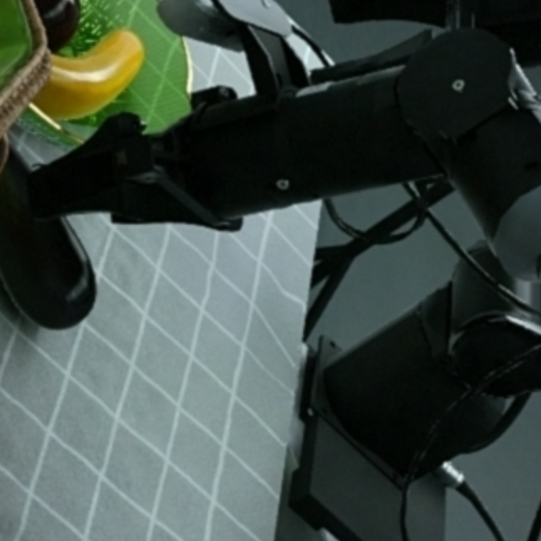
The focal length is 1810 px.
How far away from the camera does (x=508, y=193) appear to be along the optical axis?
808mm

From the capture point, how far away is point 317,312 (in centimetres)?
213.7

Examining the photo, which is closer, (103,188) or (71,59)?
(103,188)

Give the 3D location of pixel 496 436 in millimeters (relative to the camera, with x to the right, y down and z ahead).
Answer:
(156, 114, 1249)

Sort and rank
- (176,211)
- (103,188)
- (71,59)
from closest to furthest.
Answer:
(103,188), (176,211), (71,59)

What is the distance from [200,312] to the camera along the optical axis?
3.696 ft

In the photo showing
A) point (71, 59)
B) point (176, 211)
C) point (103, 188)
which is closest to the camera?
point (103, 188)

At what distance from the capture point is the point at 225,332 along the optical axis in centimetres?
113.7

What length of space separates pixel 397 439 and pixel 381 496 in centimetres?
3.9

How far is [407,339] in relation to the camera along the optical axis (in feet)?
3.764

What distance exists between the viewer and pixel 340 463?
1.152 m

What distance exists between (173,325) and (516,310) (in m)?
0.210

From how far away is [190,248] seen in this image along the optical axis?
1158 mm

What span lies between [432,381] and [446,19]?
23.8 cm

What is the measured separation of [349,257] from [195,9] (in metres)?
1.249

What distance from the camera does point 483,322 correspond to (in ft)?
3.638

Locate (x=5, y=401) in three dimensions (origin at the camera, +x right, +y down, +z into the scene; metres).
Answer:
(-0.137, 0.067, 0.931)

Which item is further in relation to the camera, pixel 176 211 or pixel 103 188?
pixel 176 211

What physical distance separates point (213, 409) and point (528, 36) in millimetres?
287

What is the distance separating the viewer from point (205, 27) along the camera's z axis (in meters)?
0.908

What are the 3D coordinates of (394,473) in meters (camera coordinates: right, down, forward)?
(0.082, 0.133, 1.194)

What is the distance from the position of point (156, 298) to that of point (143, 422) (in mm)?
105
